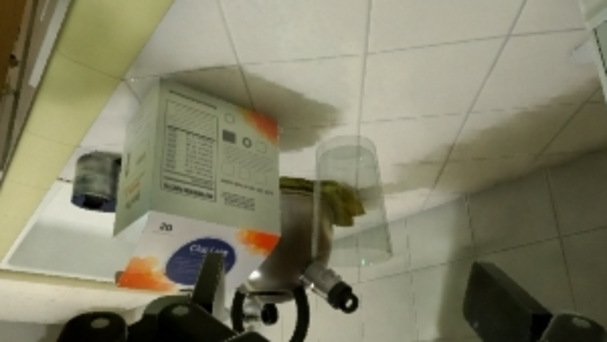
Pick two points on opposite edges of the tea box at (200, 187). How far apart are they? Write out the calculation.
Real span ≈ 15.7 cm
Endpoints: (119, 180), (278, 195)
Span in pixels = √((278 − 119)² + (195 − 180)²) = 160 px
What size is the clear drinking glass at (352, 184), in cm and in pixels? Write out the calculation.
Real span ≈ 14.9 cm
Endpoints: (352, 136), (352, 266)
Span in pixels = 266 − 136 = 130 px
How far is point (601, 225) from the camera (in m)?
0.520
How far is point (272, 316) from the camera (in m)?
0.648
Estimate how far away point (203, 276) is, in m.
0.135
